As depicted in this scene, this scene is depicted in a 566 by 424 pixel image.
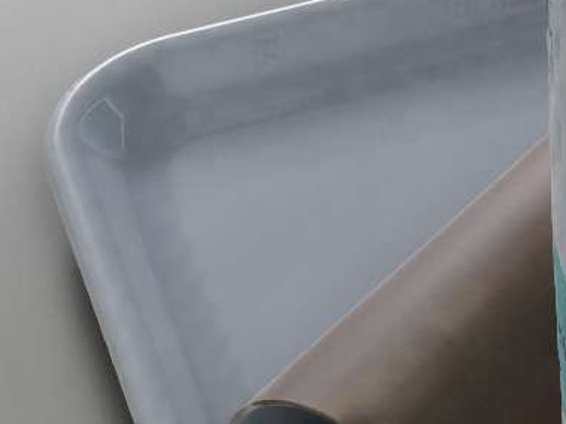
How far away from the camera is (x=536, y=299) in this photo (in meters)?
0.49

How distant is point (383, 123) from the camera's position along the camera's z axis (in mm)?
615

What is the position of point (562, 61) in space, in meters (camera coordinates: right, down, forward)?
(0.025, -0.013, 0.277)

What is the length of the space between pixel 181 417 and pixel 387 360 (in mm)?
73

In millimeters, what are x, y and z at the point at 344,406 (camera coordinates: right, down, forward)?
(9, 30, 474)

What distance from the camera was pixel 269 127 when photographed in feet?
2.02

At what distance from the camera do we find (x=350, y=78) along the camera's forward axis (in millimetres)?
625

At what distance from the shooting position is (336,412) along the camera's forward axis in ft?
1.55

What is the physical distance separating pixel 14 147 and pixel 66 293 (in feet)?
0.16

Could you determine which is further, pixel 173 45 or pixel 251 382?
pixel 173 45

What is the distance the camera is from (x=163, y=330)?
565 mm

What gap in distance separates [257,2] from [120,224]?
3.42 inches

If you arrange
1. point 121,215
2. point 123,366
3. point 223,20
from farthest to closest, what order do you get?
point 223,20, point 121,215, point 123,366

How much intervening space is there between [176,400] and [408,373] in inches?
3.14

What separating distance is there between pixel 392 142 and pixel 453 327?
0.13 meters

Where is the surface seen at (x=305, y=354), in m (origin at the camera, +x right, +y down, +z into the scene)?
(0.004, 0.023, 0.493)

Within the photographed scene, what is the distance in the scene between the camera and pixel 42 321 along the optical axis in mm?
586

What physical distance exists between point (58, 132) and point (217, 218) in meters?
0.04

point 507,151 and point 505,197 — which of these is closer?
point 505,197

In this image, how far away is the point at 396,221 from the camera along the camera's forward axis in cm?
59.2

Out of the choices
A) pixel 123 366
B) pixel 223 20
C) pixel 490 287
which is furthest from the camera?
pixel 223 20

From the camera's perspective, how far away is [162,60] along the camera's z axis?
62.2cm

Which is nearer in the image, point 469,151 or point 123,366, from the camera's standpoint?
point 123,366
